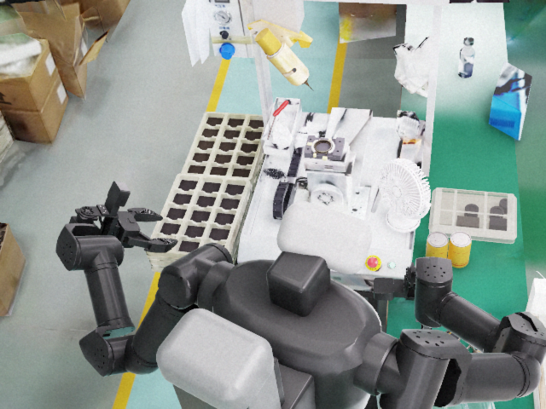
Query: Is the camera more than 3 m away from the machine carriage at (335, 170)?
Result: no
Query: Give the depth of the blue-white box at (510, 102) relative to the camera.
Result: The depth is 2.32 m.
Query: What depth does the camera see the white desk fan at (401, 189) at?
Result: Its depth is about 1.89 m.
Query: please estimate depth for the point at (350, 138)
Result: Estimated at 2.21 m.
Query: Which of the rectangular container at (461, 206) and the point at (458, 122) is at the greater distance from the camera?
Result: My answer is the point at (458, 122).
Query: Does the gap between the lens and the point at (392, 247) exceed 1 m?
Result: yes
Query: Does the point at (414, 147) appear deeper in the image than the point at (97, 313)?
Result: yes
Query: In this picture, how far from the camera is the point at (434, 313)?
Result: Looks like 1.60 m.
